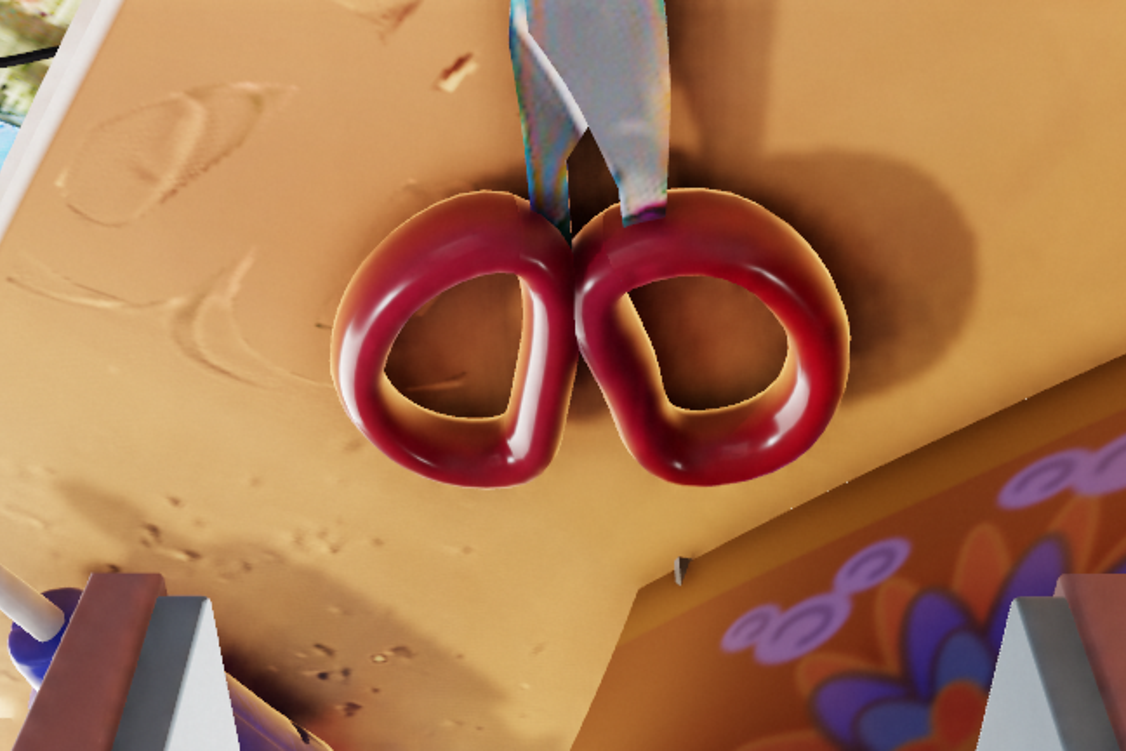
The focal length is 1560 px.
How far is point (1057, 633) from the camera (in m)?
0.09
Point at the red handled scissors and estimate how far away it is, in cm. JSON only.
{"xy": [577, 79], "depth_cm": 17.2}
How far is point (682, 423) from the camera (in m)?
0.23
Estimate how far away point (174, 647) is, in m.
0.09
